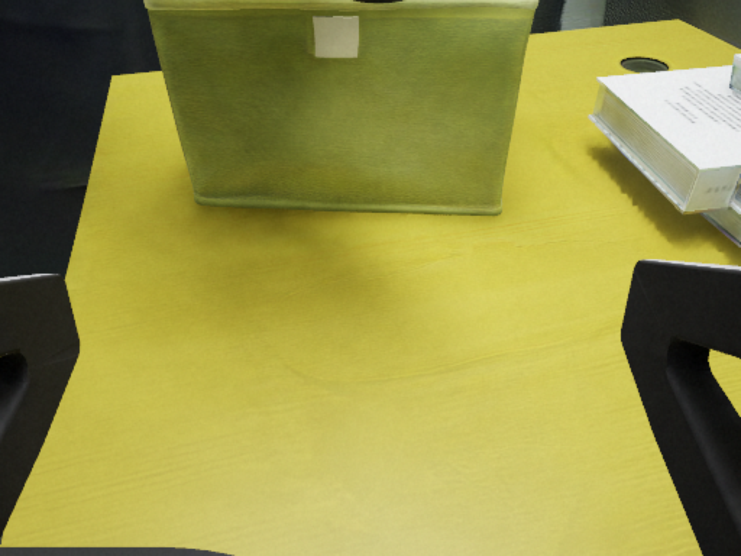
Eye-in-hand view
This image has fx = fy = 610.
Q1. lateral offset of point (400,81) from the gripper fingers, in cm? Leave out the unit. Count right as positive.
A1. 2.5

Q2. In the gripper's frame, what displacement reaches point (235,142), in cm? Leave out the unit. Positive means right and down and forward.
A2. (-10.2, 6.6, 38.9)

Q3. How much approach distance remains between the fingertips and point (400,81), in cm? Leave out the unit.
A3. 36.8

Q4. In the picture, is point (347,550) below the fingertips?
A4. yes

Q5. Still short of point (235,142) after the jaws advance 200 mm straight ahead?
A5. yes

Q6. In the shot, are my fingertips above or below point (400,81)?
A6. below

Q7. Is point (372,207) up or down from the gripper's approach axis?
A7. down

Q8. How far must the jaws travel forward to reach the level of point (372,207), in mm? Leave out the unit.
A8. 387

